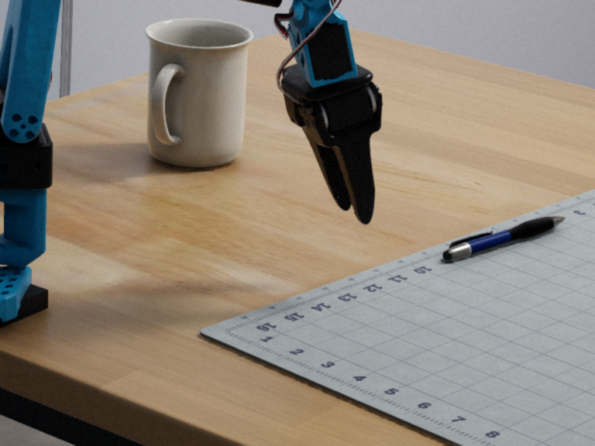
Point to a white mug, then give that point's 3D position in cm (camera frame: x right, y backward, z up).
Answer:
(211, 128), at (-6.4, -168.9, 7.1)

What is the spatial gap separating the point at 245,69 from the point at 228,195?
0.107 meters

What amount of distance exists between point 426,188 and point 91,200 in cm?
25.3

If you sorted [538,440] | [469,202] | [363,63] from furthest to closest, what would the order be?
[363,63]
[469,202]
[538,440]

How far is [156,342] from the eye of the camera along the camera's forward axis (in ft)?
4.577

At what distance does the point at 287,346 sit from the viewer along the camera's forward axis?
1.393 m

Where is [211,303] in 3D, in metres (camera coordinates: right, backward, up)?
(-0.055, -1.458, -0.052)

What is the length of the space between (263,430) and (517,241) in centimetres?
36.4

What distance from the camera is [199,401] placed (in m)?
1.318

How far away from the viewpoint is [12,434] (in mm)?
2963

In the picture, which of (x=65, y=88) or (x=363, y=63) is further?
(x=65, y=88)

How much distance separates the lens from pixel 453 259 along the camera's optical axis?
154.2 centimetres

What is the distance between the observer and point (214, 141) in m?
1.694

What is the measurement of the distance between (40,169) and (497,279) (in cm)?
32.3

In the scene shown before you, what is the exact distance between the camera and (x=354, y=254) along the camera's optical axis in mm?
1555

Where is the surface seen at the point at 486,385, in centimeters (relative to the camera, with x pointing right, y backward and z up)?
(11.3, -135.3, -9.7)

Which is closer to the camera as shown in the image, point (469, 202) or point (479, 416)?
point (479, 416)

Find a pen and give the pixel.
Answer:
(541, 228)

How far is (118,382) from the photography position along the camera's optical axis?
1.337m
